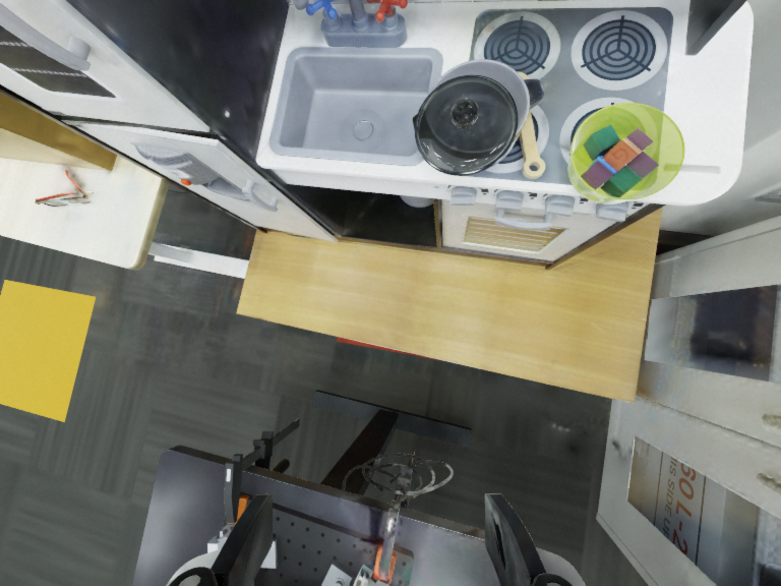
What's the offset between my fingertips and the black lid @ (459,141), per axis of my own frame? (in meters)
0.086 to the right, 0.268 up, 0.235 forward
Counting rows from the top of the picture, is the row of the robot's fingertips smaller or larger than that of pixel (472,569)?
smaller
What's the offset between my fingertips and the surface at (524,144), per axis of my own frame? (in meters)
0.184 to the right, 0.288 up, 0.287 forward
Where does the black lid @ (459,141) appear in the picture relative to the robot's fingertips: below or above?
above
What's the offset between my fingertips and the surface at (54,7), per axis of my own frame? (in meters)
0.275 to the left, 0.328 up, 0.125 forward
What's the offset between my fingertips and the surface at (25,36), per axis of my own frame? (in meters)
0.297 to the left, 0.303 up, 0.123 forward
